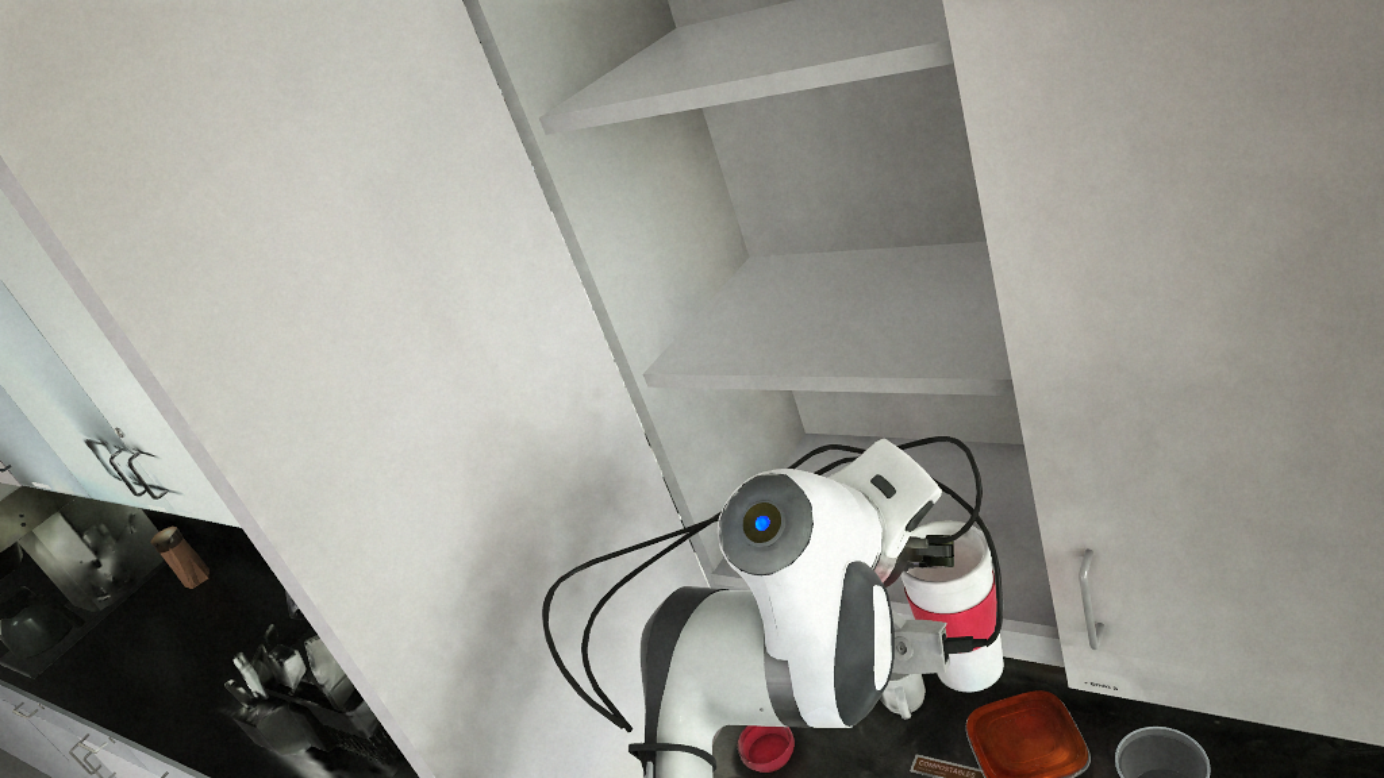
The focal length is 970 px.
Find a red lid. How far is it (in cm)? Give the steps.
Location: (780, 743)
Edges: (737, 748), (793, 748)
Size in pixels = 793 - 737 = 56 px
Physical size ≈ 9.7 cm
Distance from the camera = focal length · physical size / size in pixels = 970 · 9.7 / 56 = 168.0 cm
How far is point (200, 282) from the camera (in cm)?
62.6
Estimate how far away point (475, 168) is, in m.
0.882
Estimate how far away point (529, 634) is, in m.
0.904
